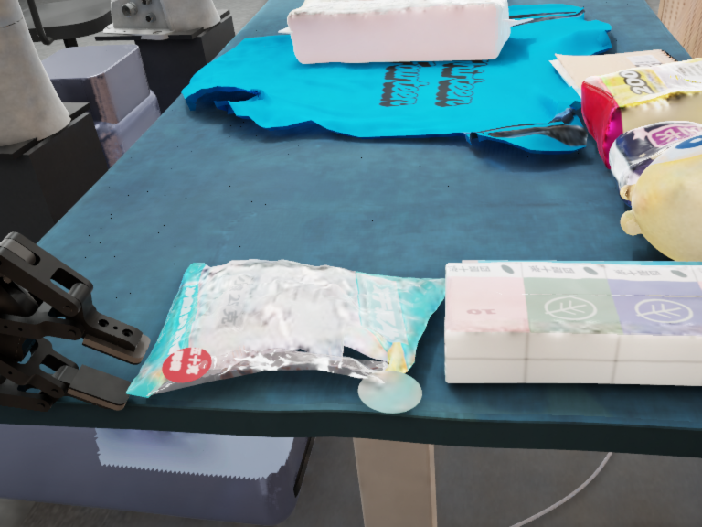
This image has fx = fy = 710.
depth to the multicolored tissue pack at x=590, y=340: 0.438 m.
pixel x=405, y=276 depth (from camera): 0.583 m.
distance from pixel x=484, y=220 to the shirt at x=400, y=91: 0.352 m.
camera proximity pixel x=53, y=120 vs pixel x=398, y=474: Pixel x=398, y=474.
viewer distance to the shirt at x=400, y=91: 0.938 m.
